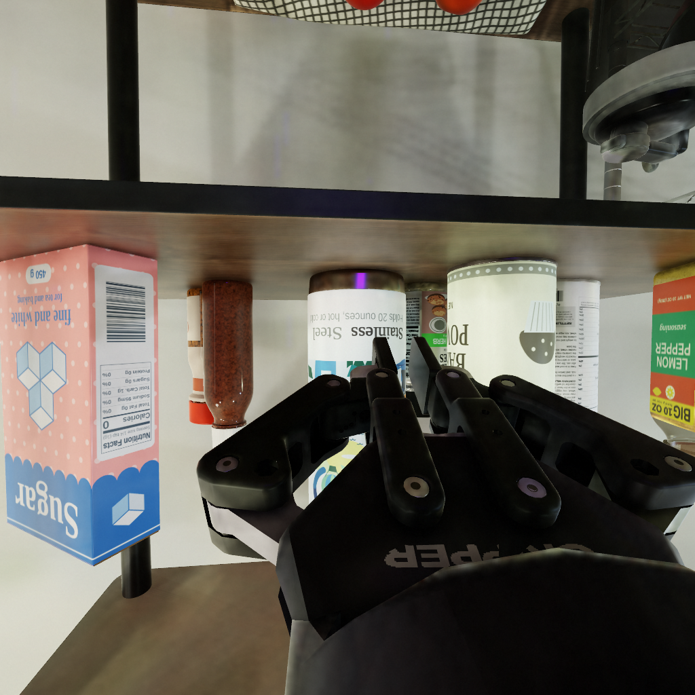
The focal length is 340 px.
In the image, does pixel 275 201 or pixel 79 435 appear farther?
pixel 79 435

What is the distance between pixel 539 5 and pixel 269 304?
0.49m

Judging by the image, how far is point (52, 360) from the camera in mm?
186

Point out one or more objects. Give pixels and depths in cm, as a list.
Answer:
- reddish-brown bottle [219,324]: 27.0 cm

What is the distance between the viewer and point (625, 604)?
34mm

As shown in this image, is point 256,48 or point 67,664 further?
point 256,48

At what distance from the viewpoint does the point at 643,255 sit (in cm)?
20.0

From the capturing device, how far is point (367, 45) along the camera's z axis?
517 mm

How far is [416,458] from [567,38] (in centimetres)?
58.5

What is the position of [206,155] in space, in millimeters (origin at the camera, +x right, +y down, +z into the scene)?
(-210, -287, 501)

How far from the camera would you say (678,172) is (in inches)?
23.09

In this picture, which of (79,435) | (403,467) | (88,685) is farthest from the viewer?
(88,685)

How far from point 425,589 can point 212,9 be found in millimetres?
596

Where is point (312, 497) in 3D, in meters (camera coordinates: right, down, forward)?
(-0.026, 0.112, 0.251)

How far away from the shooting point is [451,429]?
0.11 metres

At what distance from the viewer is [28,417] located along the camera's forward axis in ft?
0.65

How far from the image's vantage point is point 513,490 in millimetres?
72

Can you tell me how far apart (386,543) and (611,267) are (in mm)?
258
